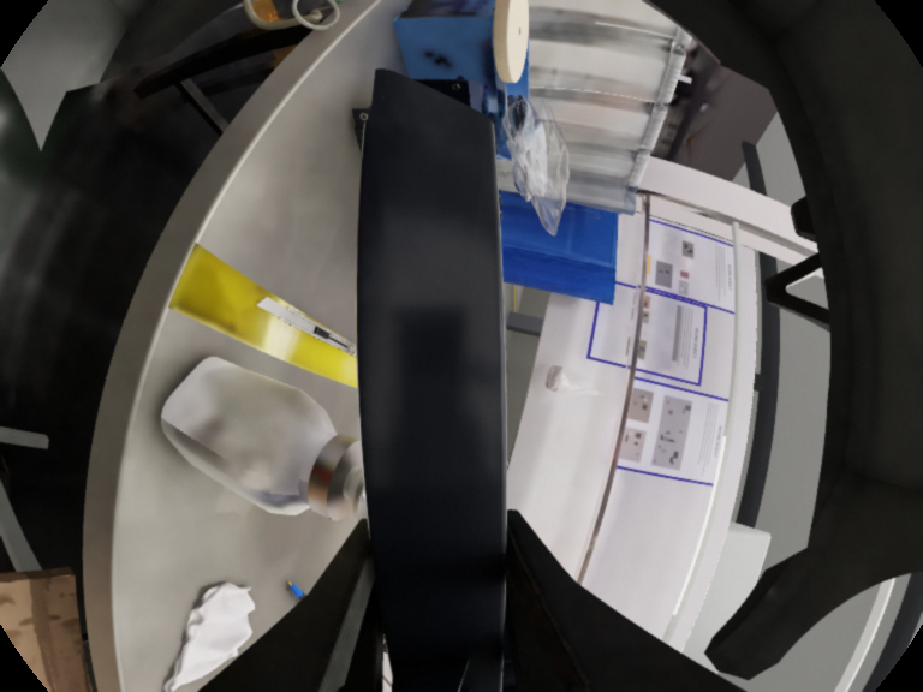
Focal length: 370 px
Operator: how far left or right do the fingers have to go to be in line with the cream polishing disc seen at 506,54
Robot: right 0.059 meters
Operator: How would the gripper need to translate, in its own coordinates, for its tips to touch the white cloth seen at 220,610?
Robot: left 0.175 meters, down 0.178 meters and forward 0.040 meters
Operator: What move do the gripper fingers need, in their own frame, to reach the clear plastic bag seen at 543,167?
Robot: right 0.118 meters, up 0.111 meters and forward 0.318 meters
Operator: how far forward must the claw go to be level with the cream polishing disc seen at 506,54
Robot: approx. 0.221 meters
